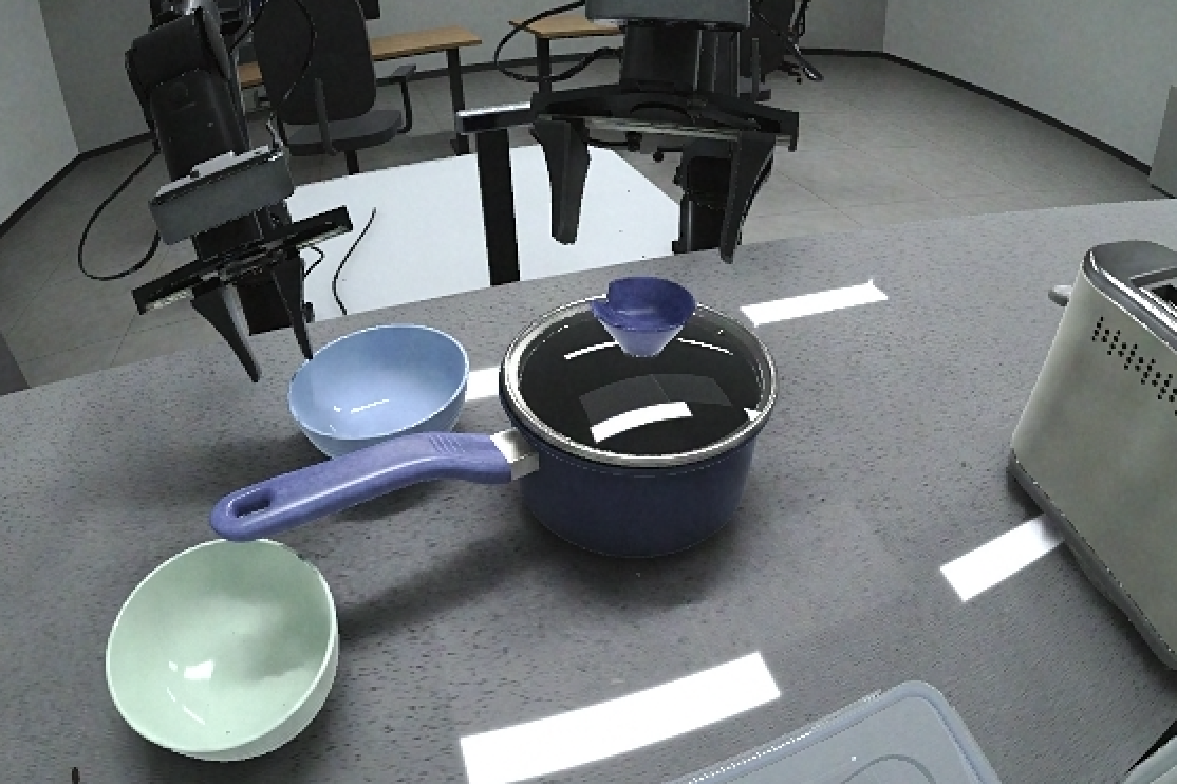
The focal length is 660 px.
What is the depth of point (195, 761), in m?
0.285
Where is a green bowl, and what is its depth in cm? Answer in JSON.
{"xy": [208, 694], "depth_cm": 31.5}
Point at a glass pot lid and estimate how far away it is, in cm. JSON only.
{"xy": [584, 398], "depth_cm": 35.5}
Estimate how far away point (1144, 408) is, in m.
0.256
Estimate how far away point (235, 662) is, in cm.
33.3
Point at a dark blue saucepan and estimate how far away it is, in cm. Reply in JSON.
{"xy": [675, 499], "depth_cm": 34.8}
